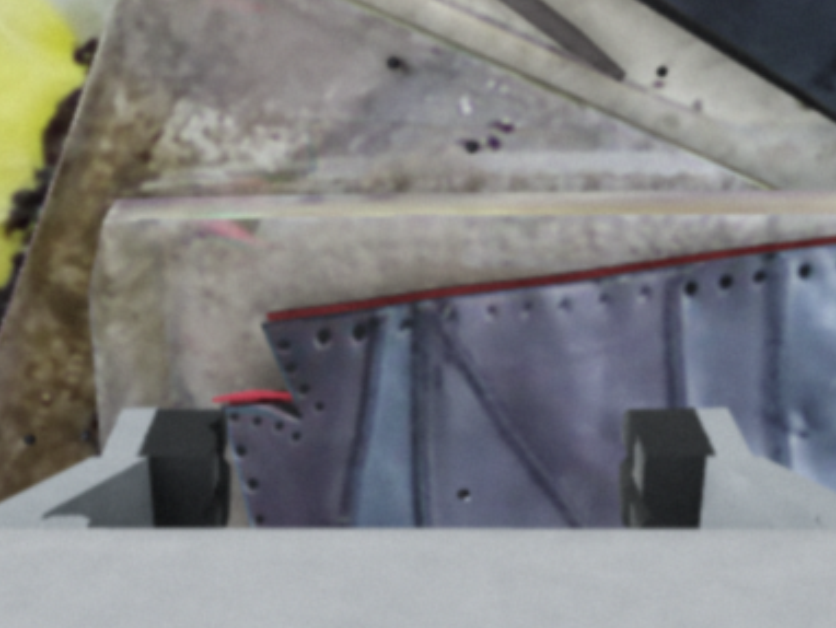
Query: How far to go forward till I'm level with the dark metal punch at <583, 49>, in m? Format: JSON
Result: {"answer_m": 0.186}
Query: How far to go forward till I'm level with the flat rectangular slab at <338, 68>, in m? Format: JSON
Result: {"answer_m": 0.174}
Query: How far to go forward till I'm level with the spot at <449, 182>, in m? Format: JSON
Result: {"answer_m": 0.175}
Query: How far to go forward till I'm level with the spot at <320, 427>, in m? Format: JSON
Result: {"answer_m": 0.136}
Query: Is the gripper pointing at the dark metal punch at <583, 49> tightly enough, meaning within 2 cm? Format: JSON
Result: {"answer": false}
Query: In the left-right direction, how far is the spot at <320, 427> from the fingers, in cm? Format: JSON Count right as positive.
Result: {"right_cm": -2.5}
